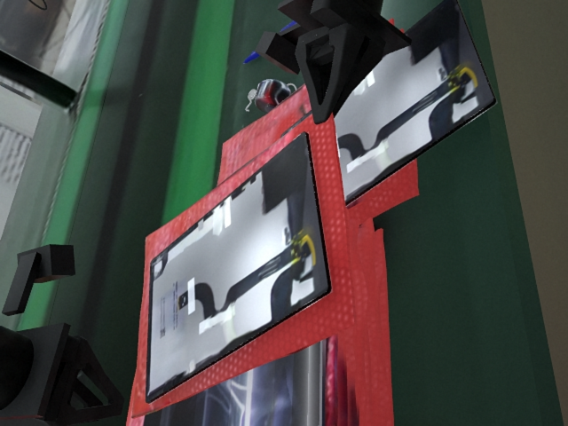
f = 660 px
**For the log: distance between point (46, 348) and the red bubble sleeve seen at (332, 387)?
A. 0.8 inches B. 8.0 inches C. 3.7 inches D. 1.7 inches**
B.

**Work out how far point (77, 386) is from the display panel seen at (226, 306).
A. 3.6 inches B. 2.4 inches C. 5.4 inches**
C.

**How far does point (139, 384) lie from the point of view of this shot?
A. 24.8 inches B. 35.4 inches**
A.

